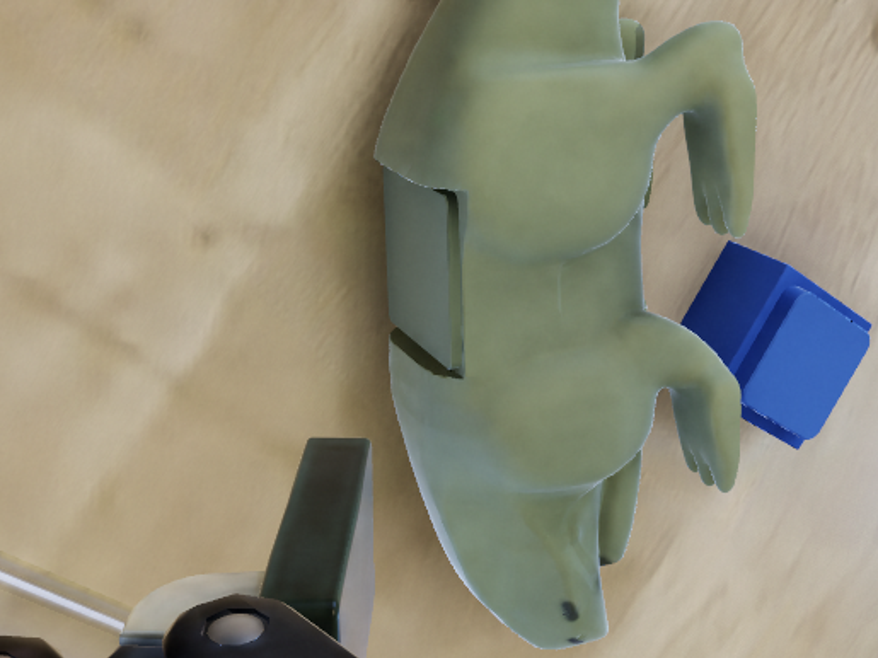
The up/down move of the end effector in its own frame that lines it up with the point at column 476, row 278 is 5 mm up.
To line the gripper up with the blue toy brick, it needs to move 23 mm right.
The lateral offset of the green toy dinosaur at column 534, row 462 from the gripper fingertips is 22 mm left.
The horizontal offset in the image from the tool tip to the point at column 863, row 403 is 60 mm right.
